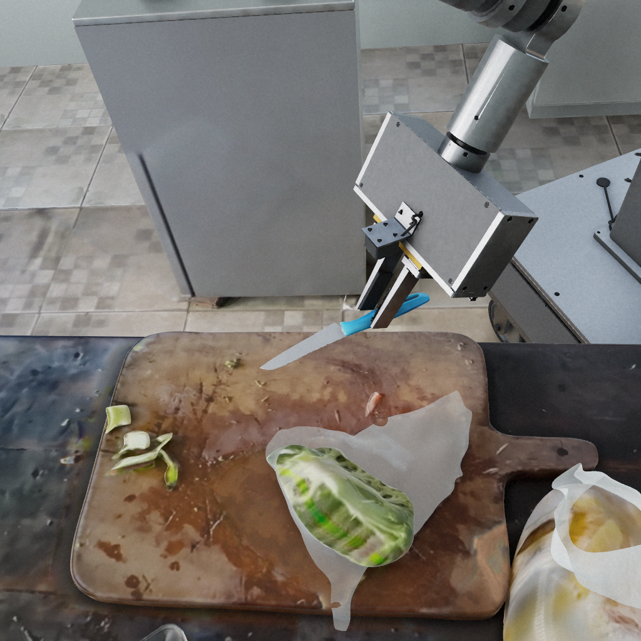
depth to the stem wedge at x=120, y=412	636 mm.
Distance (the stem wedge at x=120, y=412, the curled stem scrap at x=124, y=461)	56 mm.
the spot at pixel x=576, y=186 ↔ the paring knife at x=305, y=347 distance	963 mm.
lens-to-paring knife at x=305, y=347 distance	612 mm.
